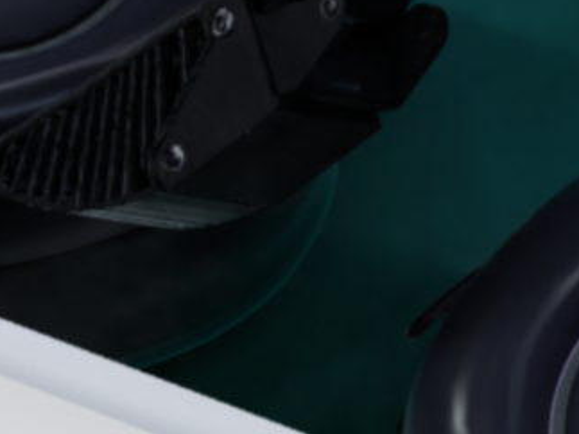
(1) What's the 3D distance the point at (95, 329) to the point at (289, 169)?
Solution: 0.4 ft
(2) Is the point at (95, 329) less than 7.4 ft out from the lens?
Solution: yes
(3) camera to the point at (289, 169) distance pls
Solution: 4.1 ft
